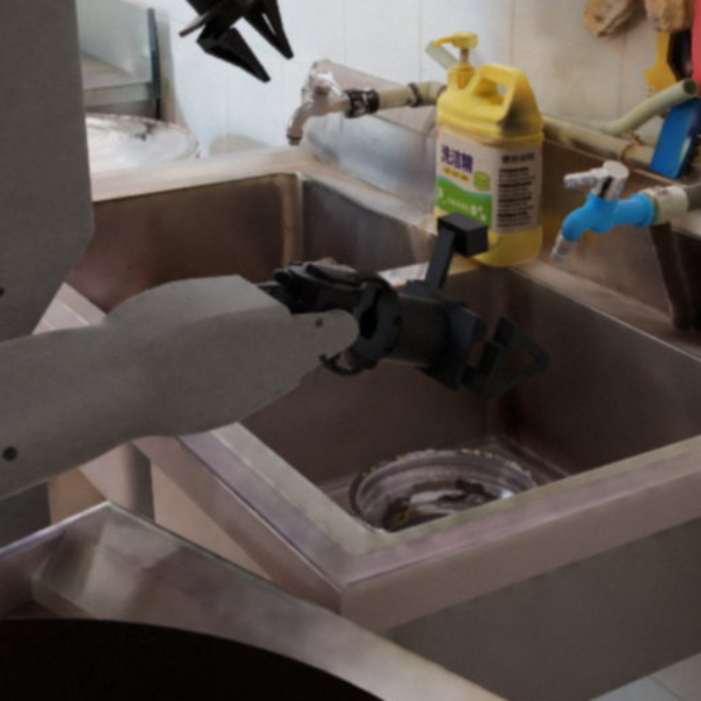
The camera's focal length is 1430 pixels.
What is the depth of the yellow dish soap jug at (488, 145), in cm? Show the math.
Real span: about 22.2 cm
Edges: (487, 263), (489, 64)
Span in the image = sqrt((489 - 487)^2 + (263 - 64)^2) = 199 px
Depth = focal length * real span / span in the image = 1430 * 22.2 / 199 = 159.5 cm
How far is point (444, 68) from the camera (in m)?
1.764
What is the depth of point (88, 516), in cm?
108.2
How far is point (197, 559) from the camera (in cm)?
102.5
